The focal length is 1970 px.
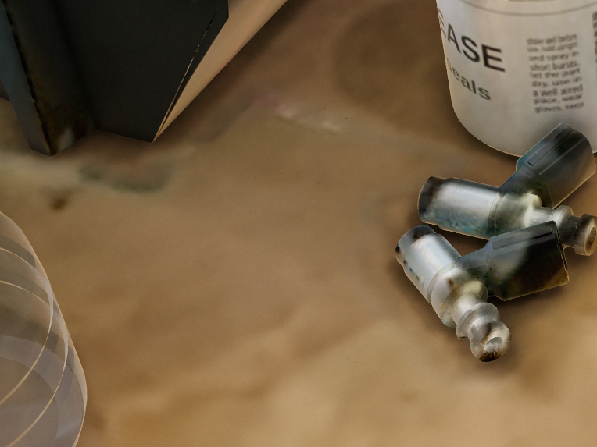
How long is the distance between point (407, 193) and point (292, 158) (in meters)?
0.033

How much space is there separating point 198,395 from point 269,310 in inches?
1.11

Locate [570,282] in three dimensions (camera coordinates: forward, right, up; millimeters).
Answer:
(443, 61, -13)

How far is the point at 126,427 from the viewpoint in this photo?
43.5 centimetres

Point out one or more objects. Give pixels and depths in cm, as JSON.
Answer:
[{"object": "small metal fitting", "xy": [474, 282], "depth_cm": 43.2}]

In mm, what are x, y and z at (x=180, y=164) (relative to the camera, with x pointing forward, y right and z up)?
(495, -30, 15)

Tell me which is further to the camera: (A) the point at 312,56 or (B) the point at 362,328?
(A) the point at 312,56

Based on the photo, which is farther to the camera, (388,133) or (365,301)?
(388,133)

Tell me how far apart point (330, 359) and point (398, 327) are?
0.056ft

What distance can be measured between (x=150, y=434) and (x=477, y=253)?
82 mm

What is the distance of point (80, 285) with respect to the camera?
0.470 metres

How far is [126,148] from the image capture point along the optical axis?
503 millimetres

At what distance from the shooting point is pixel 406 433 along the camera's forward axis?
16.55 inches

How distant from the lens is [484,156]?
47.8 centimetres

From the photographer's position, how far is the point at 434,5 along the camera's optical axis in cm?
52.2

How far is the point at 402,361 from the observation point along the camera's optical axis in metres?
0.435

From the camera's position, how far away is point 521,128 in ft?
1.523

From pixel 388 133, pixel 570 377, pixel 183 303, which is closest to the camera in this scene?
pixel 570 377
